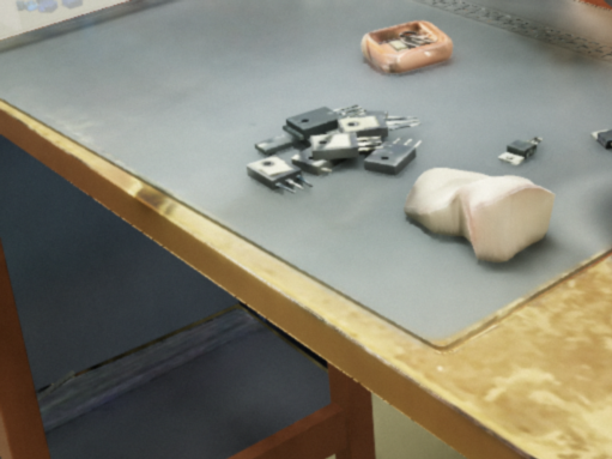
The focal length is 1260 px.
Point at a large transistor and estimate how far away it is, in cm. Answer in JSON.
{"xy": [367, 125], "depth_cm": 57.4}
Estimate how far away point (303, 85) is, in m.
0.647
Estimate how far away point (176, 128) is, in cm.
60.8
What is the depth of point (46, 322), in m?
1.661
